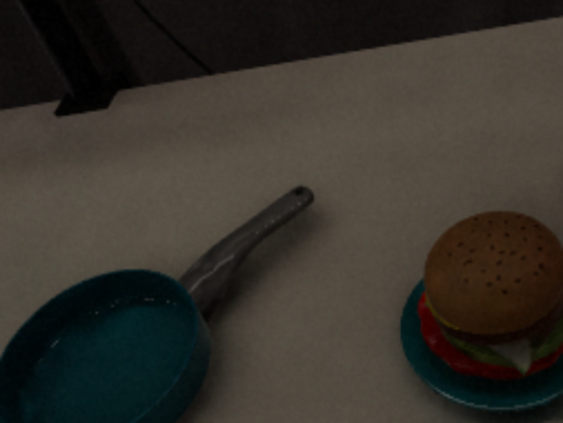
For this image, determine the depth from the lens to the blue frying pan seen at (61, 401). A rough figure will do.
40 cm.
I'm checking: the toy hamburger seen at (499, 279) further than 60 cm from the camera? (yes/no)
No.
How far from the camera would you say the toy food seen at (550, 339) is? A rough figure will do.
30 cm.
